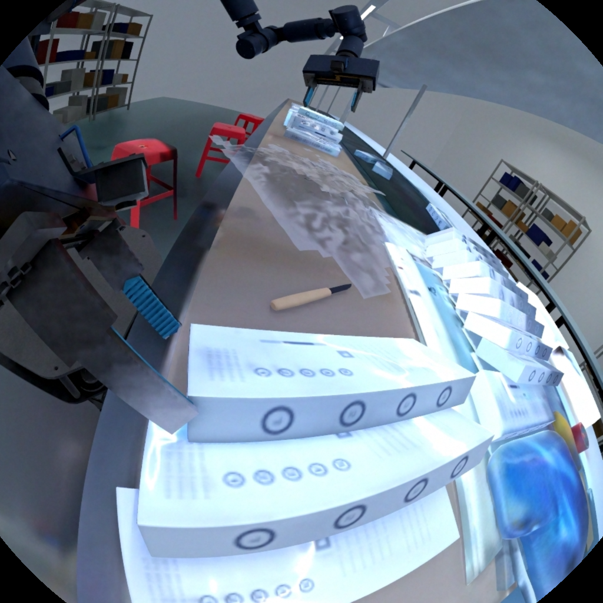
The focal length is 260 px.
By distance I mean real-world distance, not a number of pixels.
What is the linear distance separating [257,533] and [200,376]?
76 mm

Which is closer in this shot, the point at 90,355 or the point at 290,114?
the point at 90,355

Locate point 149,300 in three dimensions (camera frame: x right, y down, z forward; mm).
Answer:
(-105, -1, 161)

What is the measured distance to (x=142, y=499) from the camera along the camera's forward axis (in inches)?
2.54

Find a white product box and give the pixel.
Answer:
(265, 403)

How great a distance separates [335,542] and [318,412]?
3.32 inches

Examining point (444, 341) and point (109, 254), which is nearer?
point (109, 254)

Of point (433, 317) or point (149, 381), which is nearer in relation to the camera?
point (149, 381)

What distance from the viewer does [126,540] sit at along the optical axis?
6.9 cm

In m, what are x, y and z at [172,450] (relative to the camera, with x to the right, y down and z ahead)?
(-0.059, 0.068, 0.097)

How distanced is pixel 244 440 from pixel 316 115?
124.2 cm

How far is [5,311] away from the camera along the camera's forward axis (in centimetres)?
33.9

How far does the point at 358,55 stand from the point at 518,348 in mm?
678

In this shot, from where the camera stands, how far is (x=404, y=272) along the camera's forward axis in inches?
15.44

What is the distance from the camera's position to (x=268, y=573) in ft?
0.270

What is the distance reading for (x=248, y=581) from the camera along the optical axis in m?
0.076

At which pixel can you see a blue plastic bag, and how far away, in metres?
(529,479), 0.150 metres

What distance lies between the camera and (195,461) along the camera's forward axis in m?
0.094

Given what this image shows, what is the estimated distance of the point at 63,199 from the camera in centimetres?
6.6
